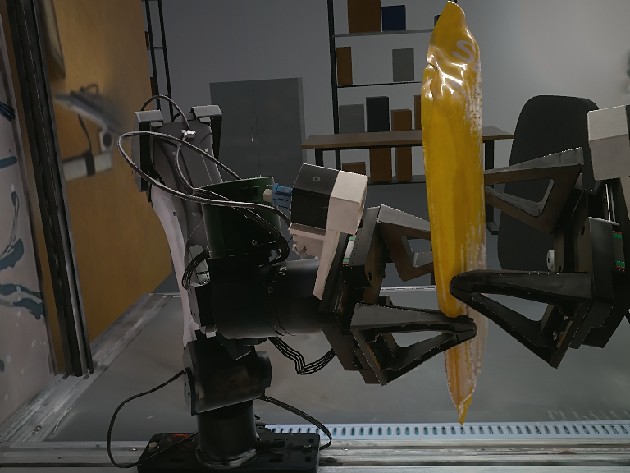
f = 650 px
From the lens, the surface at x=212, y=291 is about 516 mm away.
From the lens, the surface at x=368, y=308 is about 434 mm away.
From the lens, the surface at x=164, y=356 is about 1062 mm away.
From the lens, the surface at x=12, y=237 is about 886 mm away.
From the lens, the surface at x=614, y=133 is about 344 mm away.
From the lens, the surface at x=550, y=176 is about 446 mm away.
